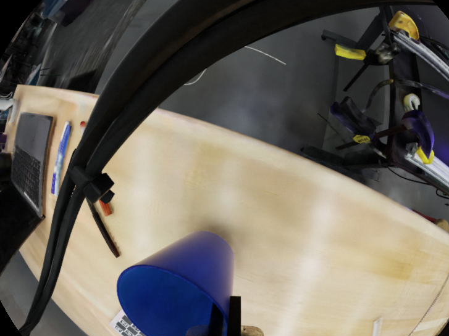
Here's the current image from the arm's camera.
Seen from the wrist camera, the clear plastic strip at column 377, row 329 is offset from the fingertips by 0.237 metres right.
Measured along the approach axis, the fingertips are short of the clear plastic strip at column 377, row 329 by 0.054 metres.
